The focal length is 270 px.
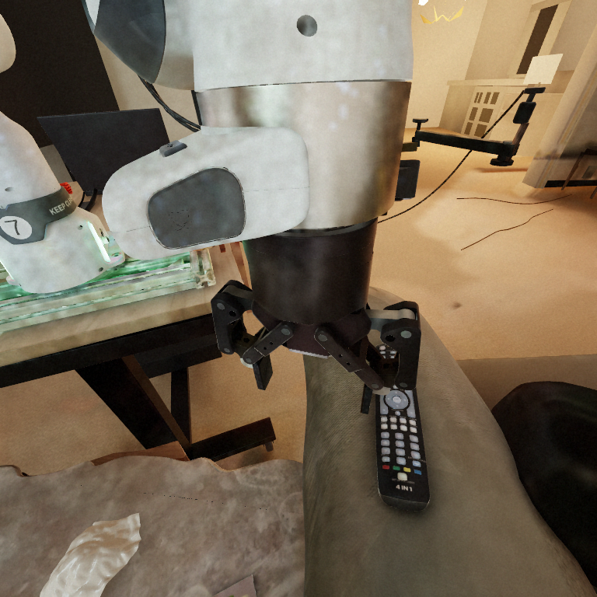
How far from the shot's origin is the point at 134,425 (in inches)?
25.13

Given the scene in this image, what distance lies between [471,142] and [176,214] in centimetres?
68.4

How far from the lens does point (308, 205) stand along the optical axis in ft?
0.33

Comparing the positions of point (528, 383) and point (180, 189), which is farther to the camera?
point (528, 383)

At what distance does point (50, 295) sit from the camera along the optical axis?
466 millimetres

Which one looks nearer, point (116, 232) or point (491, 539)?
point (116, 232)

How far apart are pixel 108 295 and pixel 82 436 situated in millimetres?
930

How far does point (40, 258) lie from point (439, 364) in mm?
640

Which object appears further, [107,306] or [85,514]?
[107,306]

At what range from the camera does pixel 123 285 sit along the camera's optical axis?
0.48 metres

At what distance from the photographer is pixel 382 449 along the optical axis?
27.6 centimetres

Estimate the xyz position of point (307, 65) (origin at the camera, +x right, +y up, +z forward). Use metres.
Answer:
(0.003, 0.067, 0.078)

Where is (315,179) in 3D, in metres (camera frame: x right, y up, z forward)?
(0.006, 0.042, 0.096)

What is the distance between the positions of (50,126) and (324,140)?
1220 millimetres

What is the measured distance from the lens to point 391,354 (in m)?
0.38

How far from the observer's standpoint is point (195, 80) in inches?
3.86

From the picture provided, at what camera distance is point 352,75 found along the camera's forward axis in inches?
3.18
